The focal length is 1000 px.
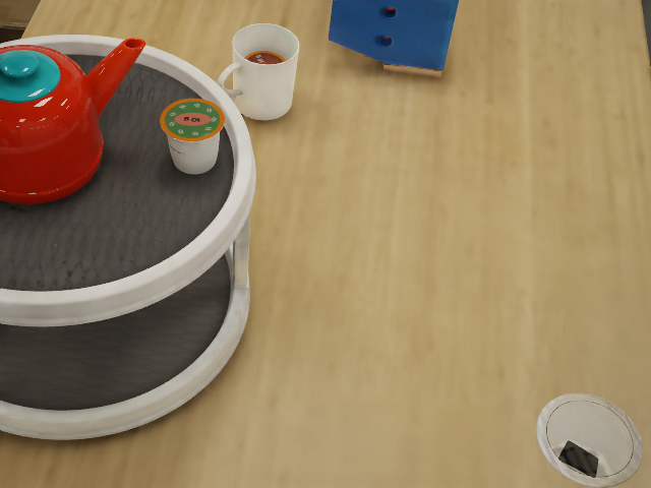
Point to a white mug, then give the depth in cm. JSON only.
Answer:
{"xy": [273, 102], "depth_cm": 109.5}

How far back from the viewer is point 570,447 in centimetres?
87.1

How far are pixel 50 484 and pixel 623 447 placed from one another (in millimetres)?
486

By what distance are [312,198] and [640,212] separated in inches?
13.79

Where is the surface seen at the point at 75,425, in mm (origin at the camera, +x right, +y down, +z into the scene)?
(-203, 148, 817)

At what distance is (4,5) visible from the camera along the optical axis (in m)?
2.32

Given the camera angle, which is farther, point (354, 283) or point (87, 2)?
point (87, 2)

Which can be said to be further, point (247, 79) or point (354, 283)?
point (247, 79)

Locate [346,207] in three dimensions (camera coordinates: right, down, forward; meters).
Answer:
(0.022, -0.037, 1.040)

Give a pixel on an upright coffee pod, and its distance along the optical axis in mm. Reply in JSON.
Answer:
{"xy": [205, 123], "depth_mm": 782}

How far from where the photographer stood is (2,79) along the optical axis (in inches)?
28.66

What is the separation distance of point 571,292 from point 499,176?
0.543 feet

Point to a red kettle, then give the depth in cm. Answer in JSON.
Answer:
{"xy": [65, 155], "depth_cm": 74.7}

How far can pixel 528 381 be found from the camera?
91.6 cm

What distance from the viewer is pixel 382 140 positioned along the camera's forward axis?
1111mm

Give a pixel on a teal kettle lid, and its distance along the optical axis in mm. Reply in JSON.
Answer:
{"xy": [31, 80], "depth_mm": 731}

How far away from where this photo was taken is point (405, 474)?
843mm

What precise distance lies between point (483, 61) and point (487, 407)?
493mm

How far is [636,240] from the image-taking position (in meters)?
1.04

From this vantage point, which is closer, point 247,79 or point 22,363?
point 22,363

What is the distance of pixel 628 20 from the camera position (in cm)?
130.0
